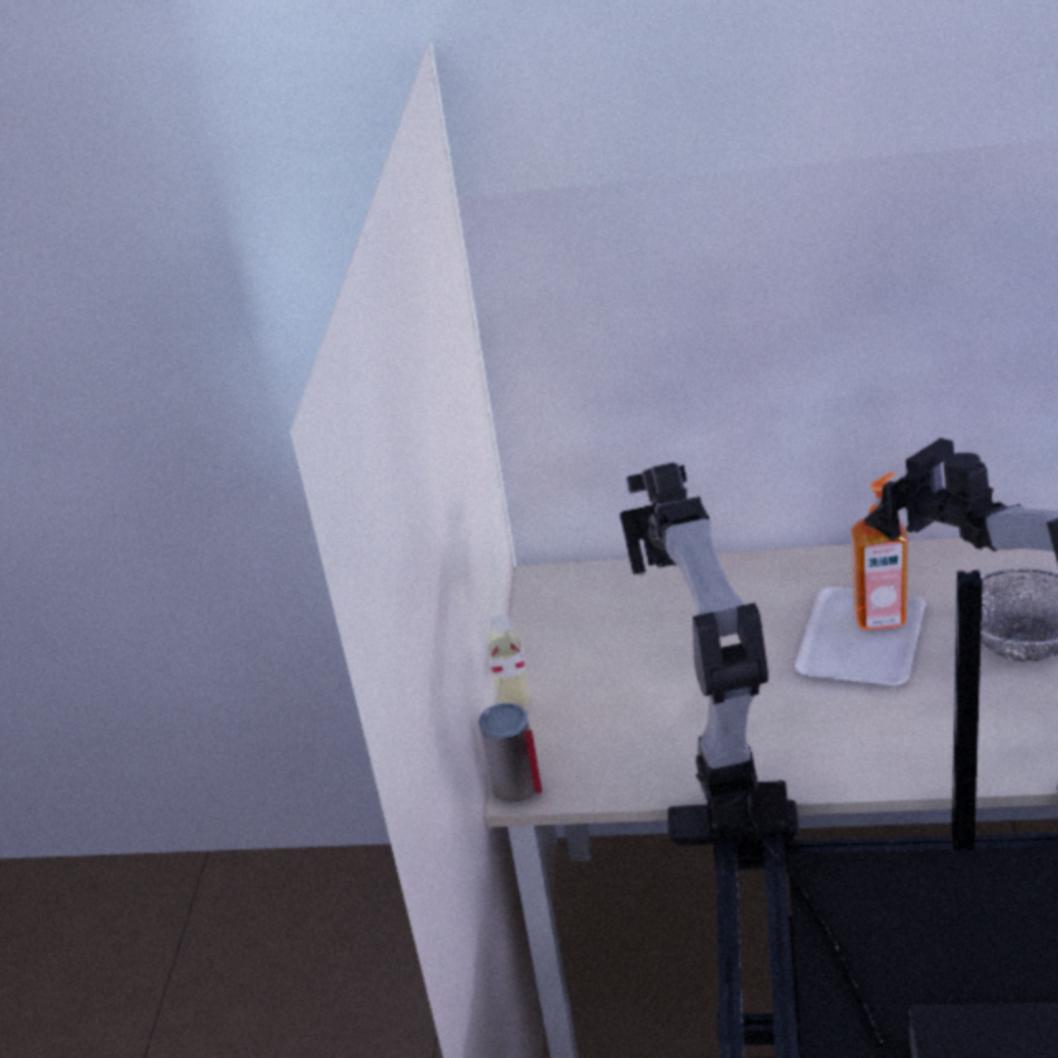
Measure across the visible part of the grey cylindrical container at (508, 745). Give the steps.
Real size ≈ 16.7 cm
Edges: (500, 702), (519, 801)
Size in pixels = √((519 - 500)² + (801 - 702)²) = 101 px
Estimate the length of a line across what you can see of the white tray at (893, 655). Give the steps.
Real size ≈ 19.0 cm
Edges: (806, 628), (915, 641)
Size in pixels = √((915 - 806)² + (641 - 628)²) = 110 px
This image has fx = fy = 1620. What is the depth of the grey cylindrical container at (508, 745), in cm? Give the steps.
Distance from the camera = focal length · real size / size in pixels = 1620 · 16.7 / 101 = 267.9 cm
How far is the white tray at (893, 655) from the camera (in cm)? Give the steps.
Distance from the camera = focal length · real size / size in pixels = 1620 · 19.0 / 110 = 279.8 cm
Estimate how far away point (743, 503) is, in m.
3.087
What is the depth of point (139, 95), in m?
2.725
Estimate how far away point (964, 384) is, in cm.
290.1
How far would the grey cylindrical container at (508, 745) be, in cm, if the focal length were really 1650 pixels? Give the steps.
Distance from the camera = focal length · real size / size in pixels = 1650 · 16.7 / 101 = 272.8 cm
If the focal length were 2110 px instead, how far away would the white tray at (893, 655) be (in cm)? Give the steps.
Distance from the camera = focal length · real size / size in pixels = 2110 · 19.0 / 110 = 364.5 cm
